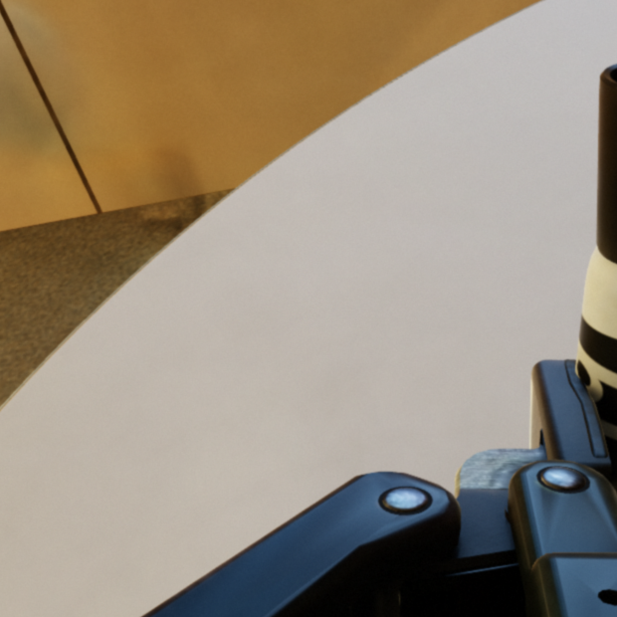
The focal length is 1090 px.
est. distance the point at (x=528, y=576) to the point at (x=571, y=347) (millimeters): 361
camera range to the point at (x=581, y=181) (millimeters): 529
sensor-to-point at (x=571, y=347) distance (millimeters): 455
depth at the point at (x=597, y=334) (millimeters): 147
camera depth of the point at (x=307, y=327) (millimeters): 502
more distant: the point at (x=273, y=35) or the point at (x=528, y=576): point at (x=273, y=35)
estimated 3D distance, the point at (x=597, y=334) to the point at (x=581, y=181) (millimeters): 399
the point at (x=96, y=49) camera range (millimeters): 1654
